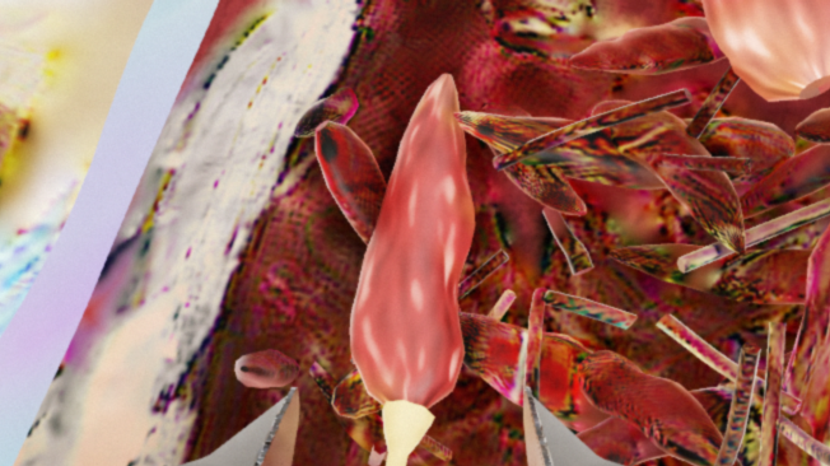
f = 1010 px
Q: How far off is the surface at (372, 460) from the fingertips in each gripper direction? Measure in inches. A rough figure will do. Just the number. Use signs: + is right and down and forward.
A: [0, 2, 3]
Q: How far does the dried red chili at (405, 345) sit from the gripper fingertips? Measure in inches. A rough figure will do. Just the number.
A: 2
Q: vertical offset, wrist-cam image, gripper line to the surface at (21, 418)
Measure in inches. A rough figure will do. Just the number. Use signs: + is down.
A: 4
